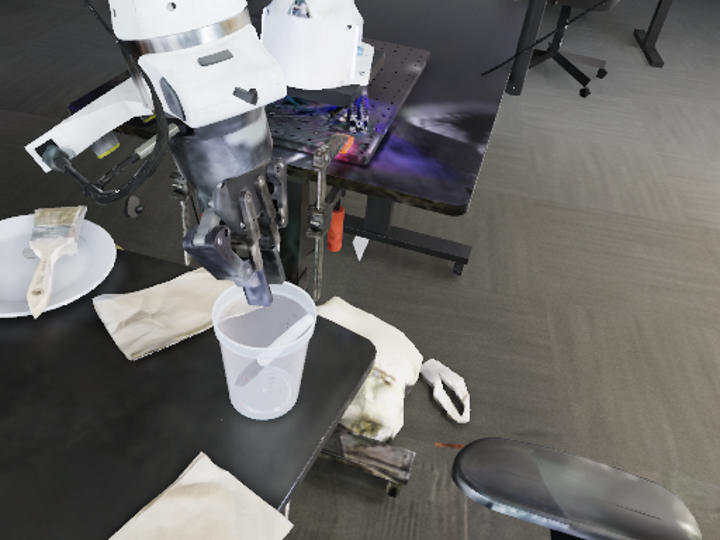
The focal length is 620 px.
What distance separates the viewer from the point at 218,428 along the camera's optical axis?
0.584 metres

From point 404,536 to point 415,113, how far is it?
0.847m

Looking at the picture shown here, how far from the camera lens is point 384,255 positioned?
2010mm

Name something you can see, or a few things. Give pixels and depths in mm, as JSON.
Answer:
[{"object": "paint brush", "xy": [63, 239], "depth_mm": 738}, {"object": "chair", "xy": [567, 490], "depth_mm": 681}]

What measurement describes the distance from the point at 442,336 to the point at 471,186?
0.955 m

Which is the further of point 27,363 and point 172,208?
point 172,208

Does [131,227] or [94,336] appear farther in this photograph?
[131,227]

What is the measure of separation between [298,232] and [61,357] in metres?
0.451

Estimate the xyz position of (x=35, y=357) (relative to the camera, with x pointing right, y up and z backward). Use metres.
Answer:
(-0.329, -0.089, -0.627)

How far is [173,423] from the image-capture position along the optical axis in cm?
58.3

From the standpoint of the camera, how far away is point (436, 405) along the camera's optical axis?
5.078ft

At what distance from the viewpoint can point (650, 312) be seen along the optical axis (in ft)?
6.294

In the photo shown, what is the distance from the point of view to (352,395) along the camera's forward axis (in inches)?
25.11

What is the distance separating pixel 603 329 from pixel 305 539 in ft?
3.554

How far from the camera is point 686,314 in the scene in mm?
1931

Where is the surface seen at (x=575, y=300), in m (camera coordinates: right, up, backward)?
(0.673, -0.094, -1.930)

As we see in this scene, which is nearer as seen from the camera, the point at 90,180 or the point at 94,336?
the point at 94,336

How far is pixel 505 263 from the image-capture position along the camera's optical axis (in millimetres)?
2041
